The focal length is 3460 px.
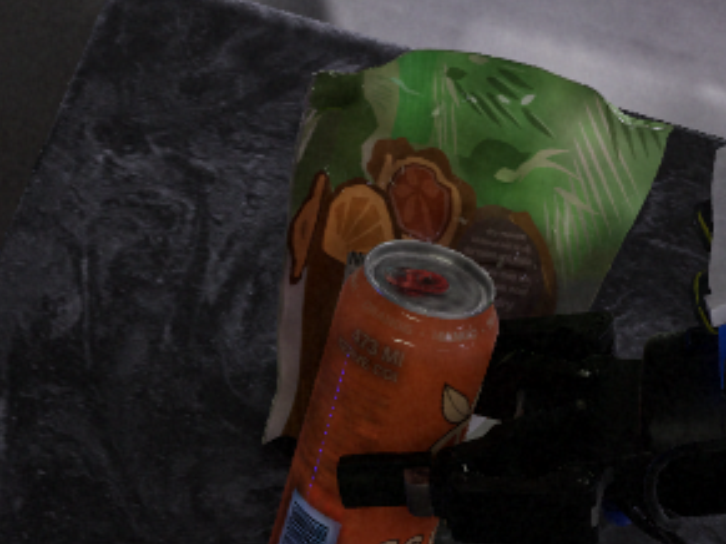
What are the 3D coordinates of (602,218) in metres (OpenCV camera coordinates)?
(0.106, -0.024, 1.530)

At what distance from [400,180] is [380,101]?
4.0 cm

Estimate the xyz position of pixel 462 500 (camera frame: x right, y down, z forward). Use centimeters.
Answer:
(3.9, 9.0, 136.2)

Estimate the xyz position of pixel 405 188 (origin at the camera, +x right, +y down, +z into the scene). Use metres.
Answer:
(0.018, -0.036, 1.502)

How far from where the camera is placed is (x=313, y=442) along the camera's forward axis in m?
1.413

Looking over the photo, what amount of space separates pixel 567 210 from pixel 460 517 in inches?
8.16

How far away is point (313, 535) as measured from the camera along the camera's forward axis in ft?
4.669

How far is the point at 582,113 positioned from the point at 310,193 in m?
0.123

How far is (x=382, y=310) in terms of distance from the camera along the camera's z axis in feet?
4.504

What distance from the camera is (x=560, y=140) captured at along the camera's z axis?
150.8 cm

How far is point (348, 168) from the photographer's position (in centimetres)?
149.6

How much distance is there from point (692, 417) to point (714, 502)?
1.55 inches

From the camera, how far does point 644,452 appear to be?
1.377 metres

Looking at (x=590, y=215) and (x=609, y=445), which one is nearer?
(x=609, y=445)

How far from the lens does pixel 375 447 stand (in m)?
1.394

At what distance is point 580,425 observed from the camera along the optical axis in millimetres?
1393

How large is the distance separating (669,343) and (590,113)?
6.01 inches

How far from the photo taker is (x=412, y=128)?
1.491 m

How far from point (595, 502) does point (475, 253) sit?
197mm
